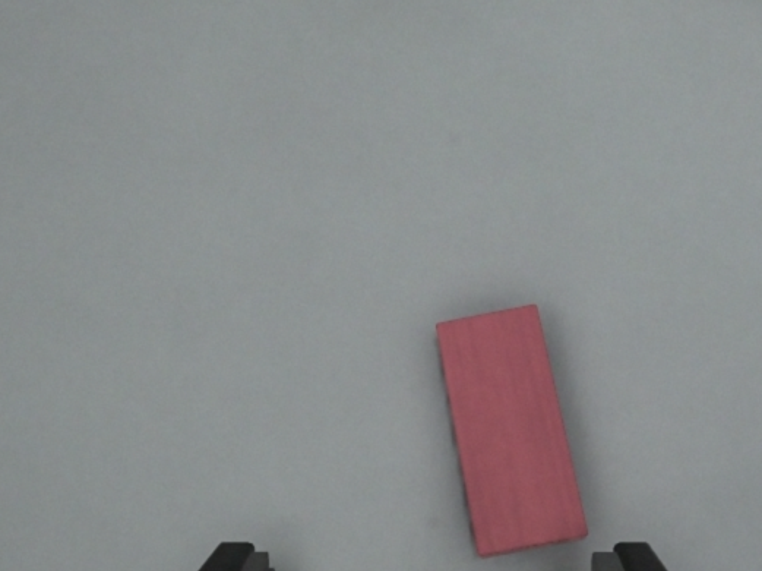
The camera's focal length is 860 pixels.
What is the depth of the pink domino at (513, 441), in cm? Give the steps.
Physical size ~ 4.3 cm
Edges: (489, 313), (533, 549)
Size in the image = sqrt((533 - 489)**2 + (549 - 313)**2) = 240 px
Depth = focal length * physical size / size in the image = 860 * 4.3 / 240 = 15.4 cm
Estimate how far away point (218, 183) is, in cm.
17.9
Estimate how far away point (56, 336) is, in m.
0.171
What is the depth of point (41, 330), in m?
0.172
